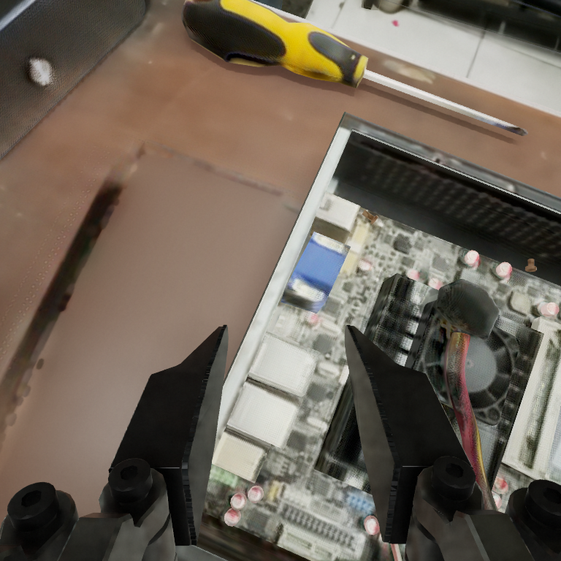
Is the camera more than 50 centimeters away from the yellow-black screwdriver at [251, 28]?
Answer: nope
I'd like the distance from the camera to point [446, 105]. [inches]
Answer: I'd estimate 10.4 inches.
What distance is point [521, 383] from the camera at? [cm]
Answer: Maybe 20.7 centimeters.
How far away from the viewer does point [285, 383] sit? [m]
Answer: Around 0.198 meters.
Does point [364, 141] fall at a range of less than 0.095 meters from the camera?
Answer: nope
